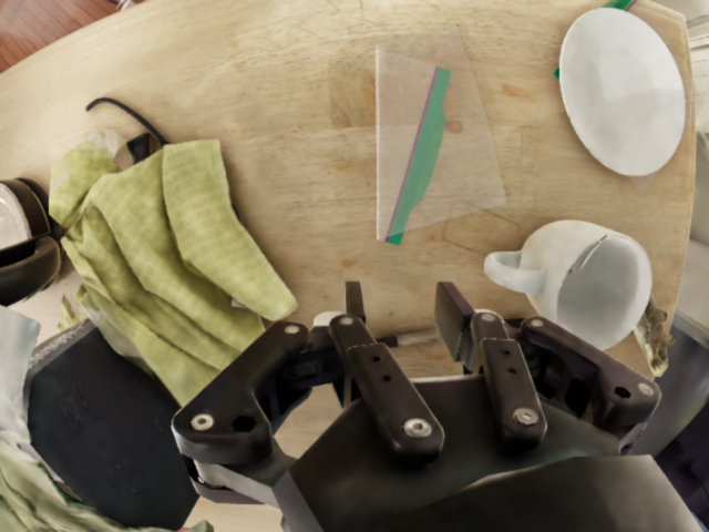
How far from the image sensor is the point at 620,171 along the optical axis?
279mm

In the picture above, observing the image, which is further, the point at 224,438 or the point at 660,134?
the point at 660,134

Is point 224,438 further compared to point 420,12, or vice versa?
point 420,12

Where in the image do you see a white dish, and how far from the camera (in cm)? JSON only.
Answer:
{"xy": [635, 125], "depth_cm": 27.6}

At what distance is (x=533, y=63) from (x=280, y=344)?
12.89 inches

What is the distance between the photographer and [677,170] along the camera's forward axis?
0.951ft

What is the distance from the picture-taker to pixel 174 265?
11.92 inches

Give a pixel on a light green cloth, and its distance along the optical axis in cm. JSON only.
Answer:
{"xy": [155, 272], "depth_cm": 28.7}

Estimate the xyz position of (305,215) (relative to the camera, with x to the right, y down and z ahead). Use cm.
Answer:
(-4.5, -4.6, 32.7)

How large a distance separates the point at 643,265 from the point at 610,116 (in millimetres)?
159

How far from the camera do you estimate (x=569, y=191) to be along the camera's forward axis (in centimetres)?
30.8

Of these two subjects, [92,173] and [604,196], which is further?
[604,196]

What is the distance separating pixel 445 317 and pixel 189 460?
4.51 inches

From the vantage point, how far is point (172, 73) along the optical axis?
28.8 cm

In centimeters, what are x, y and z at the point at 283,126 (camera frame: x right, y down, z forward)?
(-6.3, -12.3, 30.3)

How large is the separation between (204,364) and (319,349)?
28.5 cm

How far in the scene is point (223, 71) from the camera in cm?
28.8

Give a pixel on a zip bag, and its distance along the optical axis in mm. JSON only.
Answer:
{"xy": [419, 88], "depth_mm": 285}

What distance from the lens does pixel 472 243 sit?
32.8 cm

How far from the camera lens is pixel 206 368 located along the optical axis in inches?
13.89
